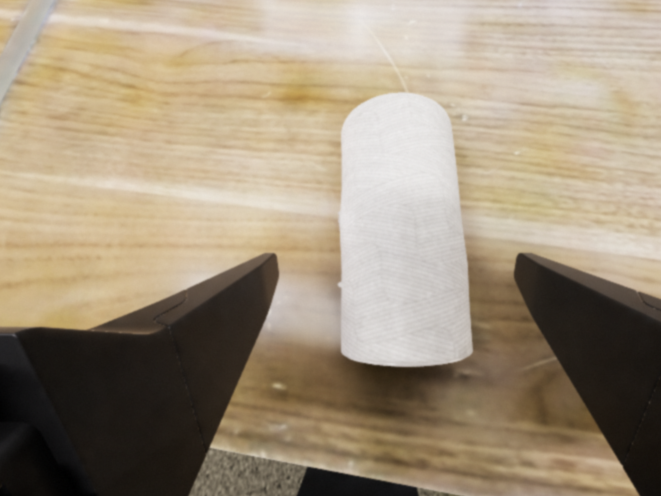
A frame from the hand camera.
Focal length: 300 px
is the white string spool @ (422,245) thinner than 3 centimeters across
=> No
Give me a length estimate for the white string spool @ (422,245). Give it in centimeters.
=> Around 9.5 centimeters, longest side.
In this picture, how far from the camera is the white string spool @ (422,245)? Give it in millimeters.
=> It's 98 millimeters away.
